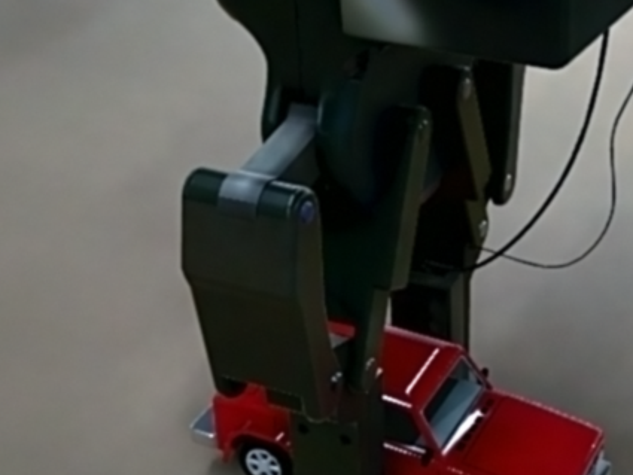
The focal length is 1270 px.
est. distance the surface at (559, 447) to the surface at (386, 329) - 5.9 cm
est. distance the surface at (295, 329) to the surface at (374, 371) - 4.4 cm
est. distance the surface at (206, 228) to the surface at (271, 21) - 4.6 cm
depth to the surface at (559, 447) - 33.9 cm
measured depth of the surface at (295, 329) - 26.6 cm
